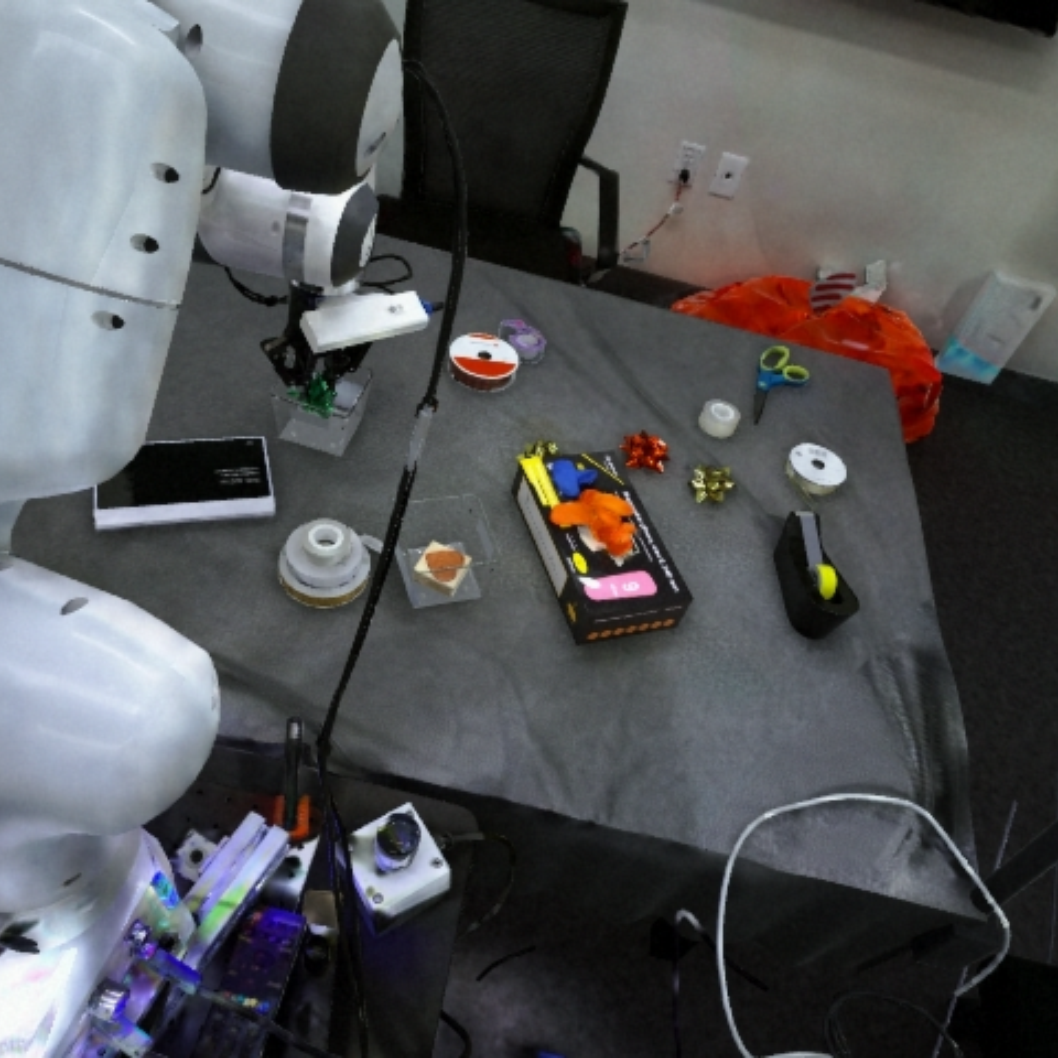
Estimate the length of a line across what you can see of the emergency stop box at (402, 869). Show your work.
Actual span ~ 8.4 cm
Endpoints: (374, 820), (425, 908)
Apparent span = sqrt((425 - 374)**2 + (908 - 820)**2) = 102 px
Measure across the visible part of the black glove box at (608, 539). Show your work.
Actual span ~ 14.1 cm
Endpoints: (544, 567), (652, 521)
Apparent span = sqrt((652 - 544)**2 + (567 - 521)**2) = 117 px
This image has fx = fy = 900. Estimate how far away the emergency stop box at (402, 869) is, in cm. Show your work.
Depth = focal length * actual span / apparent span = 900 * 8.4 / 102 = 74.1 cm
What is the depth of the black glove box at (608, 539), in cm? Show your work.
Depth = focal length * actual span / apparent span = 900 * 14.1 / 117 = 108.5 cm
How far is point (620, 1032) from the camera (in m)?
1.42
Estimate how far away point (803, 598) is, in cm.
105.6
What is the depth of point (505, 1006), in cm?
141.9
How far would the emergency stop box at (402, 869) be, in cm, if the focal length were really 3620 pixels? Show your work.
Depth = focal length * actual span / apparent span = 3620 * 8.4 / 102 = 298.1 cm
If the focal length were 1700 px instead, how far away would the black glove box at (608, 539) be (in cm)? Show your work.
Depth = focal length * actual span / apparent span = 1700 * 14.1 / 117 = 204.9 cm
